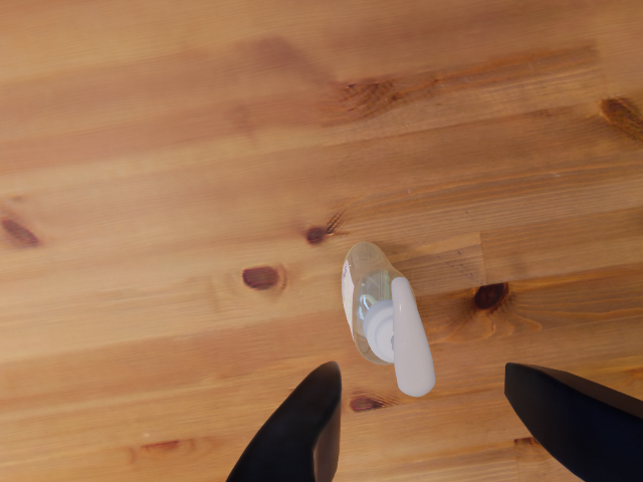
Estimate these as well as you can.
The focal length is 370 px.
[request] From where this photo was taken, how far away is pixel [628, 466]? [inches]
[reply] 4in.
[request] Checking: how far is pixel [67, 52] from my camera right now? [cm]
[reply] Depth: 32cm.
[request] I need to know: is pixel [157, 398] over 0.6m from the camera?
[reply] no
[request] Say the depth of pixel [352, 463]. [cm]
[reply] Maybe 33cm.
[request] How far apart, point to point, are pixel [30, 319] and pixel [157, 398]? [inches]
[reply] Best guess: 5in.
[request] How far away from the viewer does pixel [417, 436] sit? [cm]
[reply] It's 33cm away.
